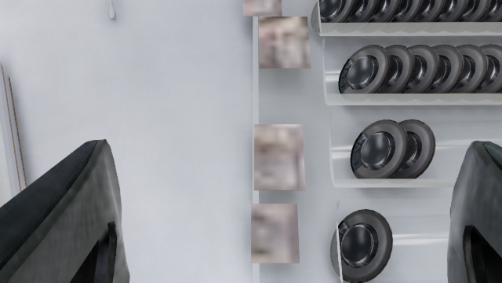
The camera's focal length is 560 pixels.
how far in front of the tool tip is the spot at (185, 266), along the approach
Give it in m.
0.094 m
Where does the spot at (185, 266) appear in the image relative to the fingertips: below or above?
below
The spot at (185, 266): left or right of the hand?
left
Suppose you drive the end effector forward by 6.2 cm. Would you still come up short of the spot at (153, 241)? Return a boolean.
true
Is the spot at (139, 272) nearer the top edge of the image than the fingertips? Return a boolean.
false
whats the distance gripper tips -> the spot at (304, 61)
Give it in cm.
20.3 cm
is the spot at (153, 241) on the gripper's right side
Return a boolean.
false
